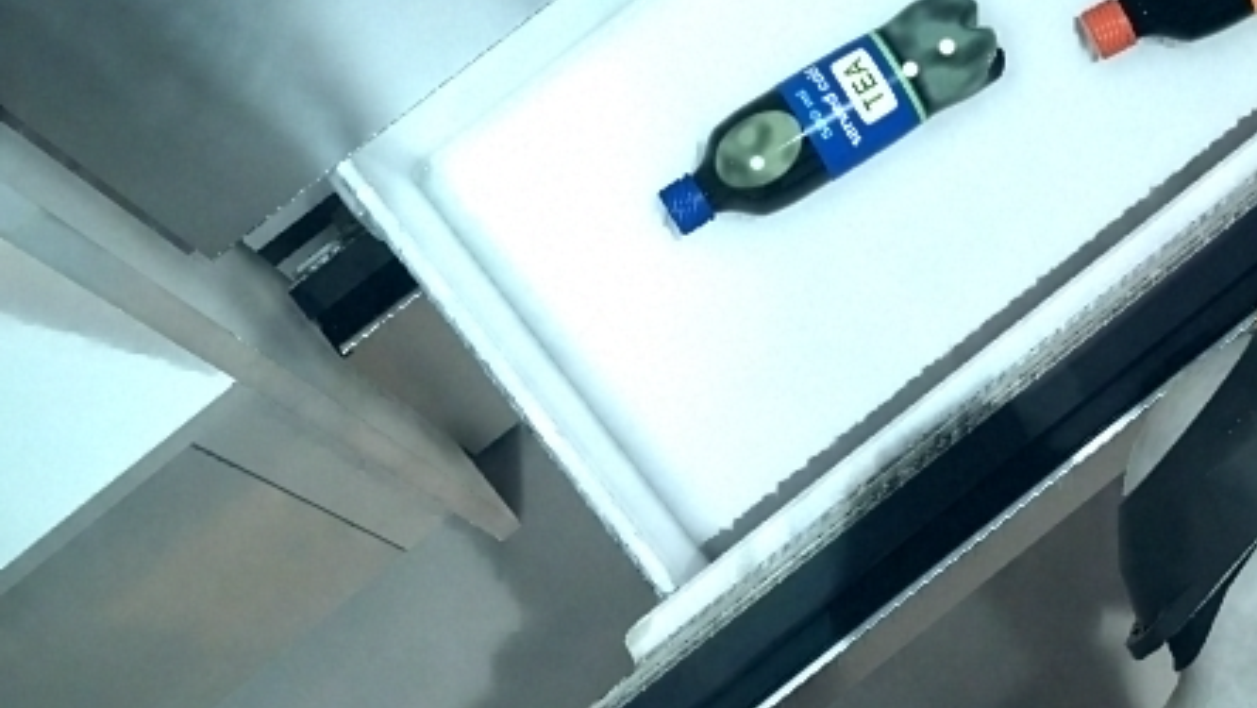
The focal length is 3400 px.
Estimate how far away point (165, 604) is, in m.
2.034
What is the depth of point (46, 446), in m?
1.671
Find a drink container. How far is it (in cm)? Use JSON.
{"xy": [799, 145], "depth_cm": 187.6}
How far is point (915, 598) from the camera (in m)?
1.725
